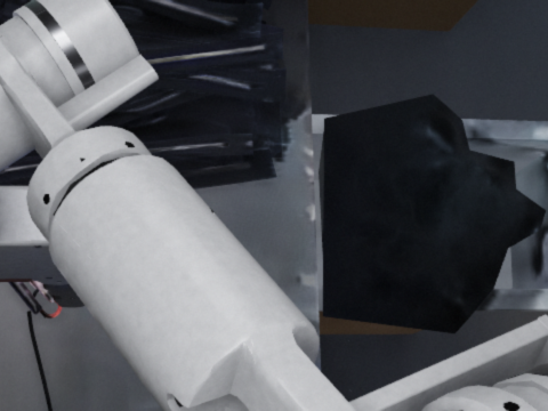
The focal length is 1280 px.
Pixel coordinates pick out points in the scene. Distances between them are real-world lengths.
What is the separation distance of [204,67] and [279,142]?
0.353ft

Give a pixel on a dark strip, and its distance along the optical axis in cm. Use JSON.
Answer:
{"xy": [206, 55], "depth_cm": 120.3}

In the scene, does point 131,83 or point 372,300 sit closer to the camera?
point 131,83

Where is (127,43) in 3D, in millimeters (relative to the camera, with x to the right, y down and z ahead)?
(-75, -82, 652)

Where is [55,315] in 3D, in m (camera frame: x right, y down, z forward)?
(-0.199, 0.100, 1.164)

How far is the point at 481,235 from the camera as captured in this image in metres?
1.549

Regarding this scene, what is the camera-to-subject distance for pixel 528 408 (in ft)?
1.654

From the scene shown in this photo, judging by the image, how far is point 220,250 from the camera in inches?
21.76

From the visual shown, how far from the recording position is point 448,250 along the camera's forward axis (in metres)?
1.532

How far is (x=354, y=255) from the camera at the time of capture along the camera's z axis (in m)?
1.515

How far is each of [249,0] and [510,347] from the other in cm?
71.8

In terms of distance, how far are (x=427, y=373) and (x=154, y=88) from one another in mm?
693

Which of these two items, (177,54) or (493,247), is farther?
(493,247)

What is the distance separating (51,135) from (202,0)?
2.041ft

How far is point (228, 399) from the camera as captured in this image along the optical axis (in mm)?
544

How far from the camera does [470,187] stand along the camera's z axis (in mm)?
1547

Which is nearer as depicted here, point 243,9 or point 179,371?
point 179,371

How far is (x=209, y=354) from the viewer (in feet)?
1.701
